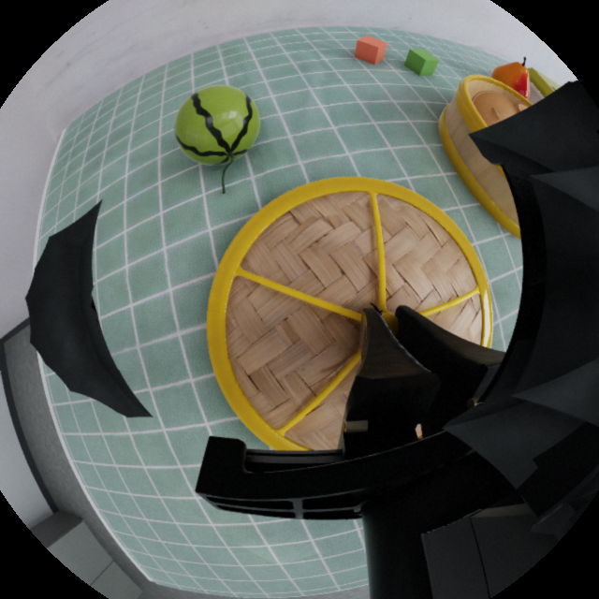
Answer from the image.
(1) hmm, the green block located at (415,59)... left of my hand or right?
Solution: Right
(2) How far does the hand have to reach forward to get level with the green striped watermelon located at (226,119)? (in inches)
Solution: 3.1 inches
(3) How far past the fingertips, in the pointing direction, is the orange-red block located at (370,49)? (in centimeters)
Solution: 23.4 centimeters
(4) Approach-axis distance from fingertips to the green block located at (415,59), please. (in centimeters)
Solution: 23.6 centimeters
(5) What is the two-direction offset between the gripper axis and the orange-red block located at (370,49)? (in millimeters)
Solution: Right: 50 millimeters, up: 280 millimeters
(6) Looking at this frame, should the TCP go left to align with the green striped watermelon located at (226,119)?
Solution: Yes
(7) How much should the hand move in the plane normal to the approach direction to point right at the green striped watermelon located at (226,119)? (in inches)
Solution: Left: 4.0 inches, up: 4.8 inches
